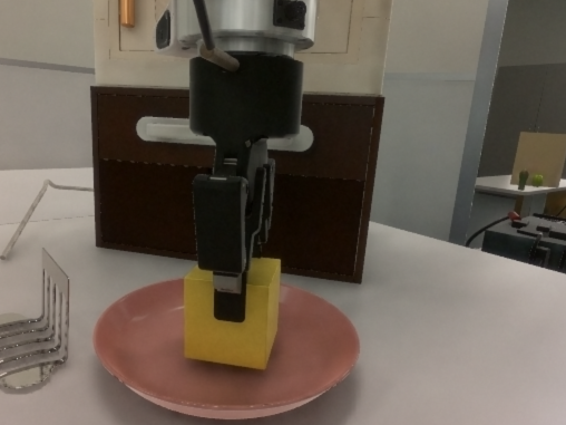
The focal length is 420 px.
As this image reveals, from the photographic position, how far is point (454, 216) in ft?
3.507

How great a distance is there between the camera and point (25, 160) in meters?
1.179

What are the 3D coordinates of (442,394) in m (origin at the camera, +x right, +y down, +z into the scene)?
(0.111, 0.128, 0.305)

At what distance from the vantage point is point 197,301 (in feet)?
0.926

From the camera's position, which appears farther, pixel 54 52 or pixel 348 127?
pixel 54 52

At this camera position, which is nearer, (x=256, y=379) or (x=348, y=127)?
(x=256, y=379)

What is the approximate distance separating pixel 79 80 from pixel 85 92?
3.6cm

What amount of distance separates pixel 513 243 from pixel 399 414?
0.562 m

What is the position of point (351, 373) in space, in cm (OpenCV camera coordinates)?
(5.0, 12.0, 31.8)

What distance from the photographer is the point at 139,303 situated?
35.3cm

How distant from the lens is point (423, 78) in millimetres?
1048

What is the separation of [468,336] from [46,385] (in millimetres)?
350

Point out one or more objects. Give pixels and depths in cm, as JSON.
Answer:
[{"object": "silver metal rack", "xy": [16, 378], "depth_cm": 26.1}, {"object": "yellow cube", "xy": [203, 324], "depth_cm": 28.5}]

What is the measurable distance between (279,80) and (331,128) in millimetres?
223

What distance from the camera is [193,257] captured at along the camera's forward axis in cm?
52.2

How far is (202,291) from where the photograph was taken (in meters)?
0.280

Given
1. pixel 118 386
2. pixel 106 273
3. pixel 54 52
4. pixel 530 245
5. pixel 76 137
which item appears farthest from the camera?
pixel 76 137

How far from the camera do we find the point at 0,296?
38.1 cm
